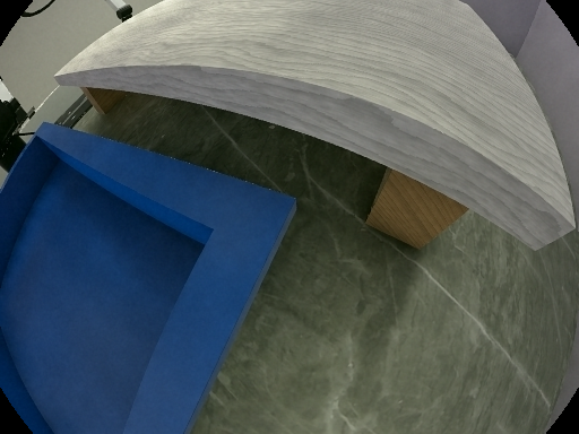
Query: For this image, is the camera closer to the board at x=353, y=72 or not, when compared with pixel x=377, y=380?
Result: Yes.
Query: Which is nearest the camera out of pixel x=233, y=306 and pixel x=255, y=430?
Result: pixel x=233, y=306
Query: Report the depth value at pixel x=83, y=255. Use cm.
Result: 13.8
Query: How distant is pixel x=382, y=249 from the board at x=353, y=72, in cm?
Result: 10.6
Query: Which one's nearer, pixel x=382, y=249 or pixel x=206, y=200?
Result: pixel x=206, y=200
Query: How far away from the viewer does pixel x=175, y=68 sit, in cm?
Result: 6.9
